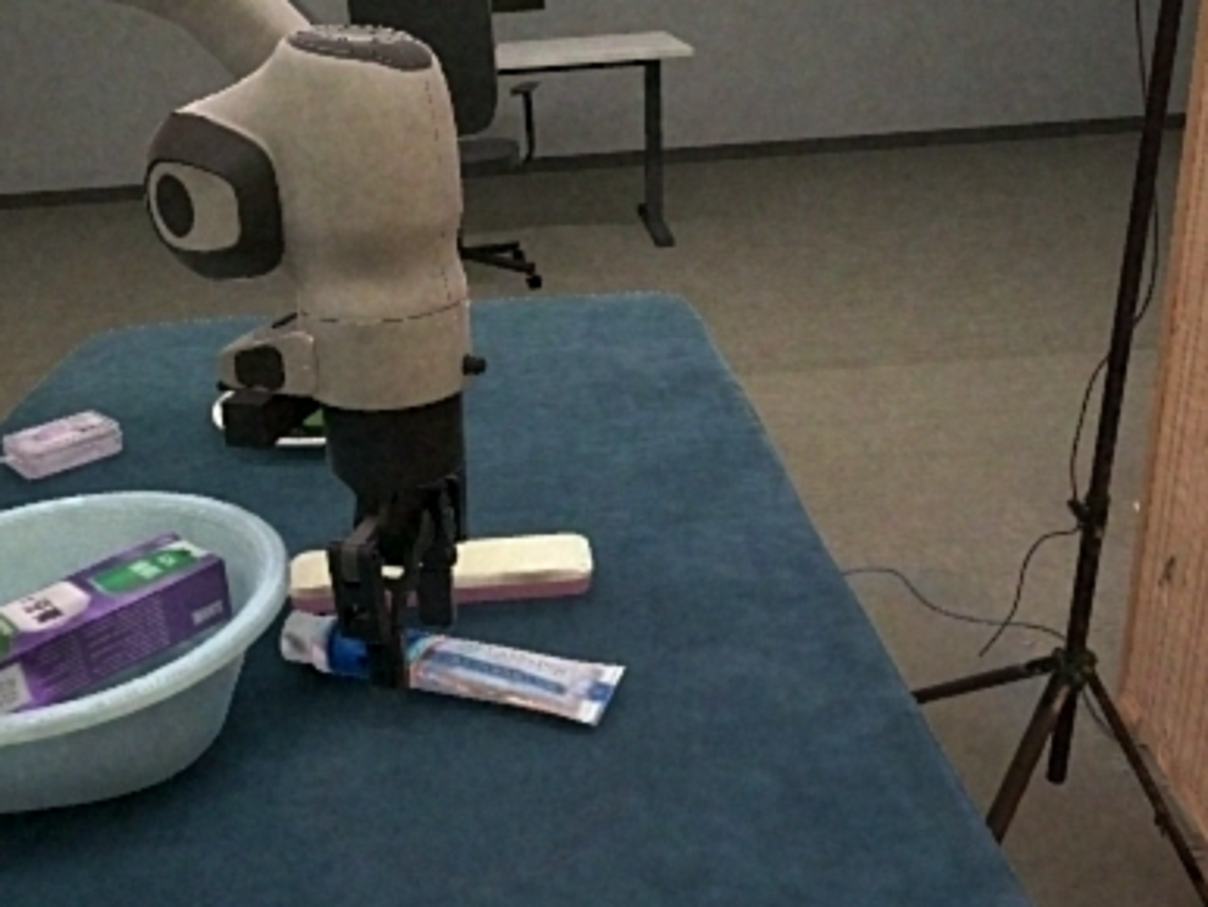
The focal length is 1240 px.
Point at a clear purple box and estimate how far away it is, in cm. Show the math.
Pixel: (86, 439)
Endpoints: (3, 462), (118, 428)
Span in the image = √((118 - 3)² + (462 - 428)²) = 120 px
Actual span ≈ 10.0 cm
Depth = focal length × actual span / span in the image = 1240 × 10.0 / 120 = 103.3 cm
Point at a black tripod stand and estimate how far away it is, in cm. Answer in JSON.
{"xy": [1078, 670], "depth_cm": 156.9}
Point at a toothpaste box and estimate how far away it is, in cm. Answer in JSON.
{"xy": [189, 580], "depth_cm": 70.5}
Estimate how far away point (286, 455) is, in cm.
105.8
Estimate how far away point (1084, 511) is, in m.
1.497
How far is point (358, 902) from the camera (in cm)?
56.3
